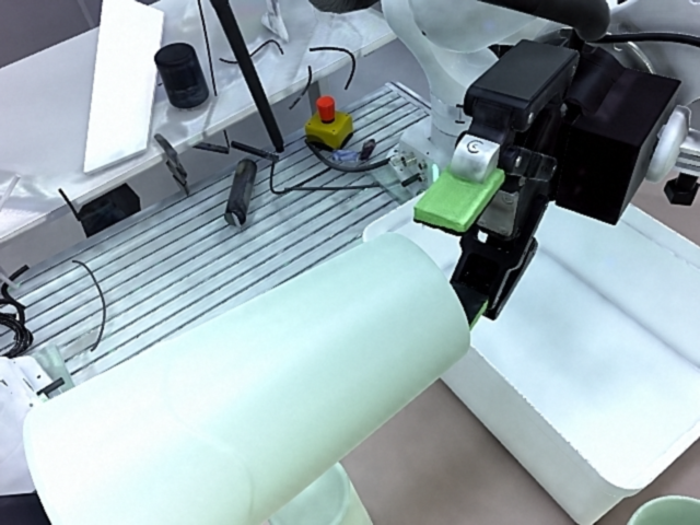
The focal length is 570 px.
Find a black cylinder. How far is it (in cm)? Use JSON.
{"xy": [181, 56], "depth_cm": 105.3}
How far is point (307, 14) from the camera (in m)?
1.316
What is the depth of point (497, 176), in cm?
23.6
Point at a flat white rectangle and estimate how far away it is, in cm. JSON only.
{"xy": [130, 26], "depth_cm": 134.6}
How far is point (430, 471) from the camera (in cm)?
58.9
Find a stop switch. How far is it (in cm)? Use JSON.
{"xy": [325, 125], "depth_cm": 112.8}
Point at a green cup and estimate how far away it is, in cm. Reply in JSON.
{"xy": [326, 342], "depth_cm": 21.1}
